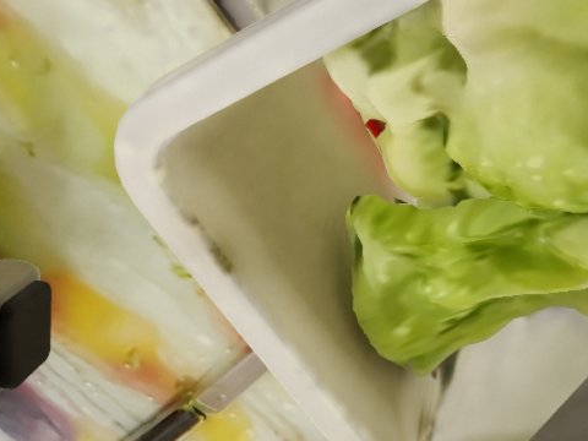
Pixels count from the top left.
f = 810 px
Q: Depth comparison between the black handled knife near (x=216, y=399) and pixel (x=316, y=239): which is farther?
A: The black handled knife near (x=216, y=399).
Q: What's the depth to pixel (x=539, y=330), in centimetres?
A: About 30.1 cm.
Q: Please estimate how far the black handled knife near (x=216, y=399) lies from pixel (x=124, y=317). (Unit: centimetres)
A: About 6.6 cm.
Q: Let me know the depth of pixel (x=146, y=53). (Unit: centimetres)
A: About 32.5 cm.
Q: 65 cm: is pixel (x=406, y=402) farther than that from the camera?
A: No.
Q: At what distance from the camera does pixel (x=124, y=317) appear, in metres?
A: About 0.420 m.
